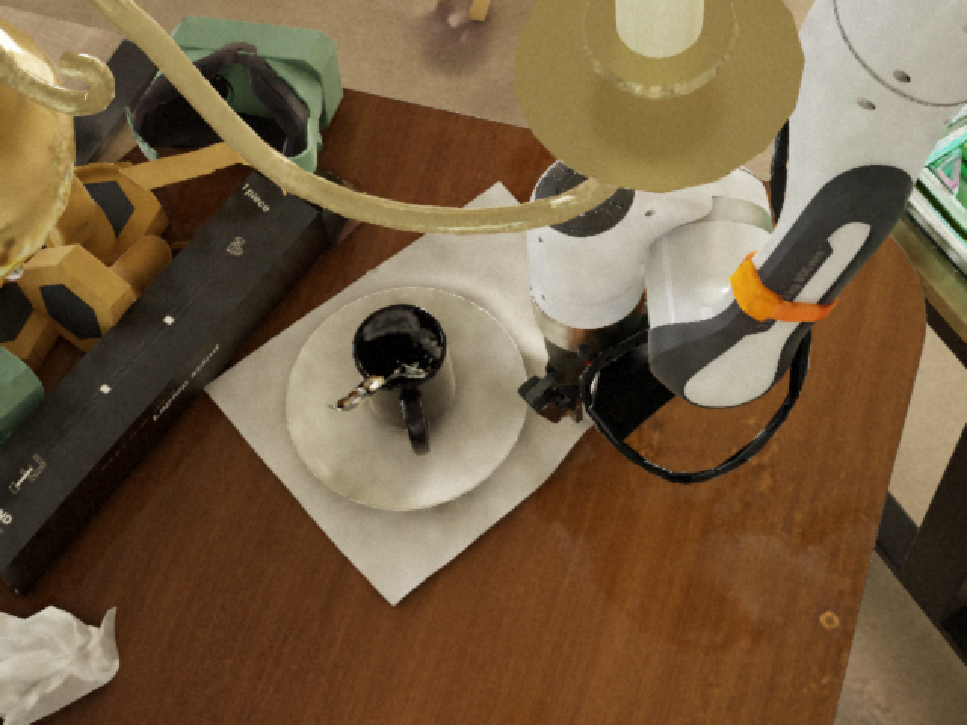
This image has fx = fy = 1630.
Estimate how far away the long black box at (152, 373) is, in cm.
151.1
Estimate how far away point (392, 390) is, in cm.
139.0
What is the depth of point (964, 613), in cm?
212.9
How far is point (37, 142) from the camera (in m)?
0.570
